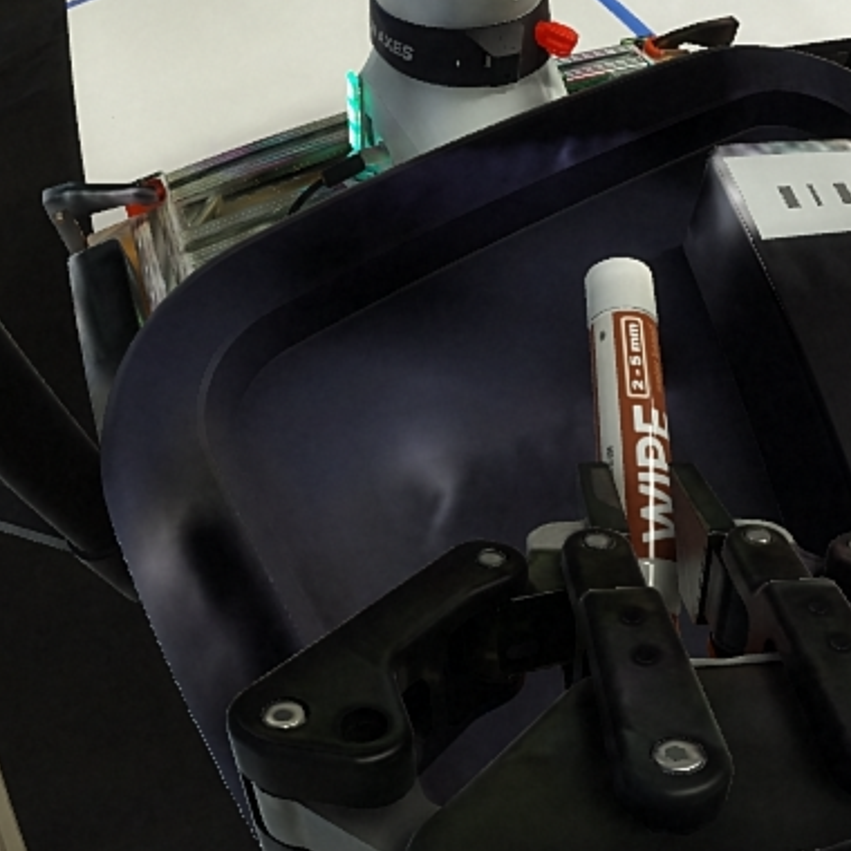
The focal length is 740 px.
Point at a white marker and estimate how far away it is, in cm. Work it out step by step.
Pixel: (634, 428)
Opposite edges: (596, 439), (669, 435)
Span in pixels = sqrt((669 - 596)**2 + (439 - 435)**2) = 73 px
True span ~ 1.7 cm
Distance = focal length * true span / span in pixels = 740 * 1.7 / 73 = 17.2 cm
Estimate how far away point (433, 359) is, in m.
0.267
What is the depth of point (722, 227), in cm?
24.6
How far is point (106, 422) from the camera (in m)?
0.234
